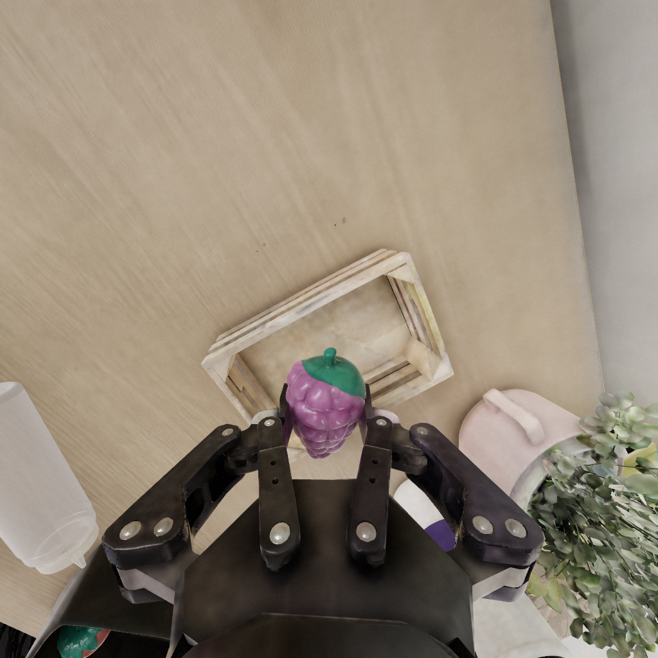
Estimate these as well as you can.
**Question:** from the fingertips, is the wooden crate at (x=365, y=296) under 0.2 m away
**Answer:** Yes.

